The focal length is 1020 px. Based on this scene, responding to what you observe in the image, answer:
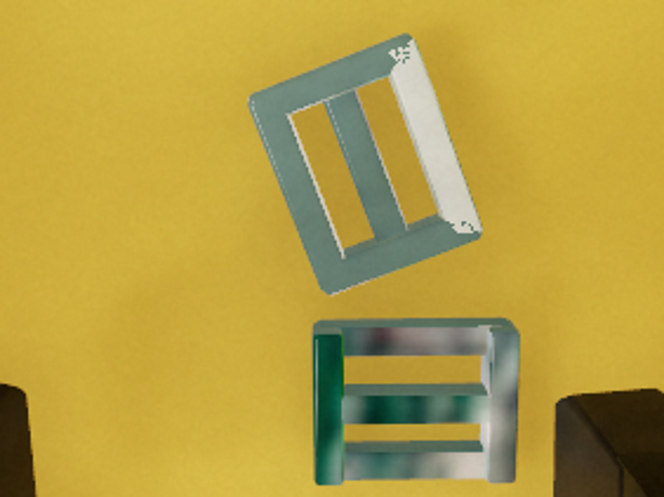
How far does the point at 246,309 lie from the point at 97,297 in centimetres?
1.5

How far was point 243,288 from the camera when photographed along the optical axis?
10.0 centimetres

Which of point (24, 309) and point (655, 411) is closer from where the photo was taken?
point (655, 411)

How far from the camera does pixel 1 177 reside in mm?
98

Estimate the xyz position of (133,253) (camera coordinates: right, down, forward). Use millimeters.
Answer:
(-19, 0, 99)

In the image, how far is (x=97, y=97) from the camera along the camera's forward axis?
96 millimetres

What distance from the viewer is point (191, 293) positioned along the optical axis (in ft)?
0.327

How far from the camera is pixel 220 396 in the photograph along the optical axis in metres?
0.102

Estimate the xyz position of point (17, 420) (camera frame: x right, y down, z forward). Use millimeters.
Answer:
(-26, 14, 84)

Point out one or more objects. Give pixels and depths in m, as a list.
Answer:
- plastic clip (500,418): 0.097 m

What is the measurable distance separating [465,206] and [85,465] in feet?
0.153

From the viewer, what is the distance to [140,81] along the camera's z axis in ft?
0.315

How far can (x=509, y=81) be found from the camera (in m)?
0.096

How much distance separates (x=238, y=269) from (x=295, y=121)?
0.051ft

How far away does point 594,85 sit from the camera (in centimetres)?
9.7

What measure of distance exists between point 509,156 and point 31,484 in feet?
0.174
